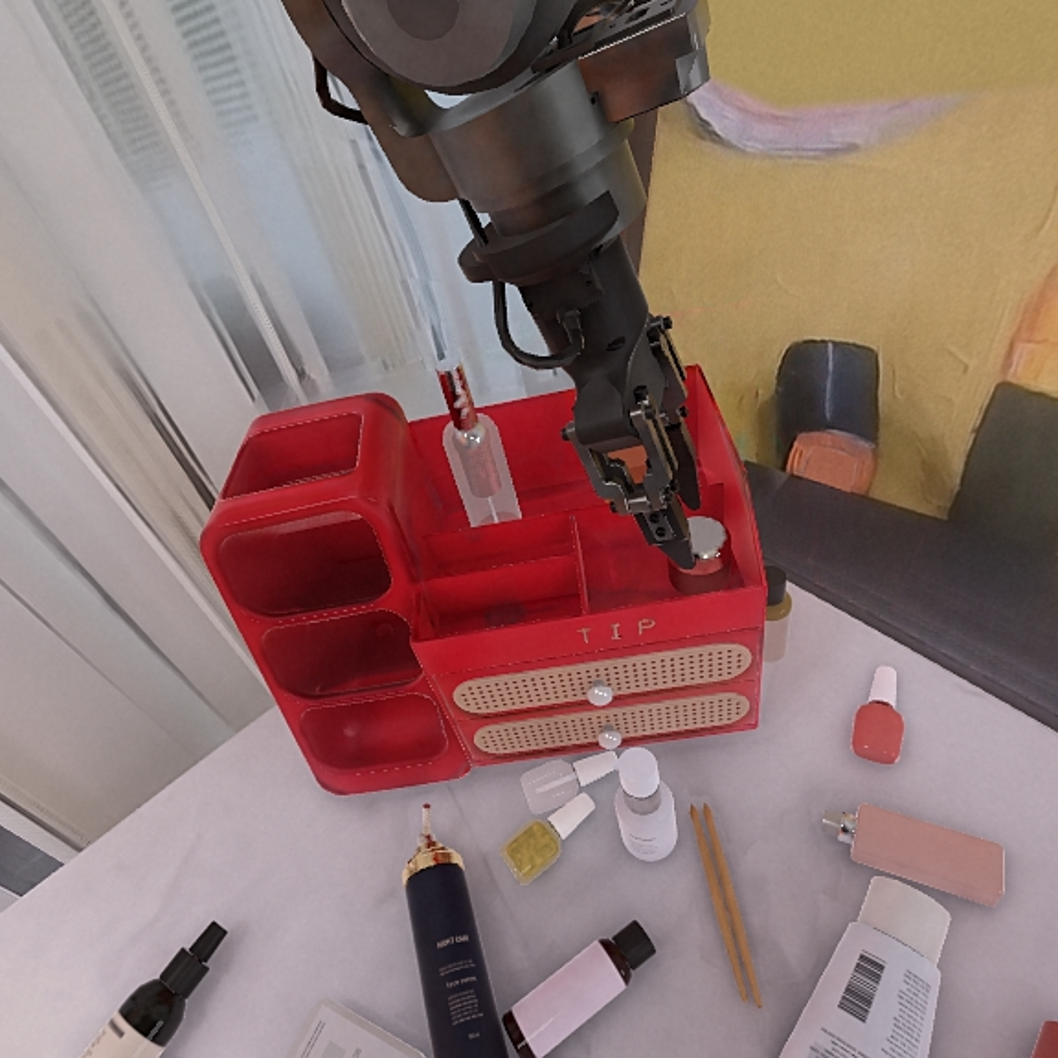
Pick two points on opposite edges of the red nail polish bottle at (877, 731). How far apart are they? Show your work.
Actual size ≈ 4.3 cm
Edge pixels: (874, 761), (881, 701)
Apparent size = √((881 - 874)² + (761 - 701)²) = 60 px
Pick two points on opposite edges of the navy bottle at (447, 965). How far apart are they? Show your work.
Actual size ≈ 4.1 cm
Edge pixels: (418, 972), (484, 957)
Apparent size = √((484 - 418)² + (972 - 957)²) = 68 px
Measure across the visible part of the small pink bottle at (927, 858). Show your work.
Actual size ≈ 3.6 cm
Edge pixels: (919, 883), (938, 826)
Apparent size = √((938 - 919)² + (883 - 826)²) = 60 px
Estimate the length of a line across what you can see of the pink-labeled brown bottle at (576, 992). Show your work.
Actual size ≈ 7.9 cm
Edge pixels: (512, 1043), (623, 955)
Apparent size = √((623 - 512)² + (1043 - 955)²) = 142 px
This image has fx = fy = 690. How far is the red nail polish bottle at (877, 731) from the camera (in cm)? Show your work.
Distance = focal length · actual size / apparent size = 690 · 4.3 / 60 = 49.5 cm
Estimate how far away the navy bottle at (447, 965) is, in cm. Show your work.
Distance = focal length · actual size / apparent size = 690 · 4.1 / 68 = 41.6 cm
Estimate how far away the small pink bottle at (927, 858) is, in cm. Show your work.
Distance = focal length · actual size / apparent size = 690 · 3.6 / 60 = 41.4 cm
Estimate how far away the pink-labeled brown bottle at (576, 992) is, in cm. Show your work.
Distance = focal length · actual size / apparent size = 690 · 7.9 / 142 = 38.4 cm
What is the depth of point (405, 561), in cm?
43.8
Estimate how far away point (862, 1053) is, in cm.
35.8
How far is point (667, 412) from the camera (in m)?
0.373
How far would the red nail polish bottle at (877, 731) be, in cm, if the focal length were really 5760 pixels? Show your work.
Distance = focal length · actual size / apparent size = 5760 · 4.3 / 60 = 412.8 cm
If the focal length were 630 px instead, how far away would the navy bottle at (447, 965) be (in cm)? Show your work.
Distance = focal length · actual size / apparent size = 630 · 4.1 / 68 = 38.0 cm
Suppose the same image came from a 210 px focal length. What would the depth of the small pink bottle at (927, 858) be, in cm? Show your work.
Distance = focal length · actual size / apparent size = 210 · 3.6 / 60 = 12.6 cm
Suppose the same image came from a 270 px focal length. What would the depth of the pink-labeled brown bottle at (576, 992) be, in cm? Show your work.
Distance = focal length · actual size / apparent size = 270 · 7.9 / 142 = 15.0 cm
